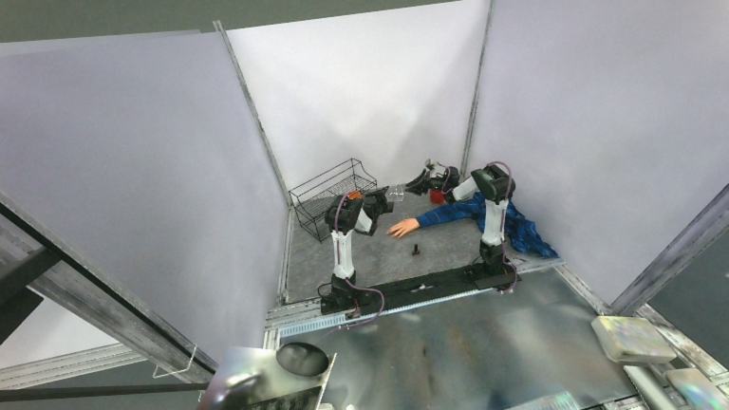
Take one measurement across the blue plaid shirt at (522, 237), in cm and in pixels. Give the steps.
Actual size ≈ 12.7 cm
Opposite edges: (510, 246), (535, 229)
Size in the image = √((535 − 510)² + (246 − 229)²) = 30 px
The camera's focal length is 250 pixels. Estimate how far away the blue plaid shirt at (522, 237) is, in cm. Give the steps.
Distance = focal length × actual size / size in the image = 250 × 12.7 / 30 = 105.8 cm
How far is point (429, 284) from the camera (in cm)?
100.8
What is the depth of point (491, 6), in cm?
112.0
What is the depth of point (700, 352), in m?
0.741
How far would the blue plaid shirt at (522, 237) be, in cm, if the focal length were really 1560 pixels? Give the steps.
Distance = focal length × actual size / size in the image = 1560 × 12.7 / 30 = 660.4 cm
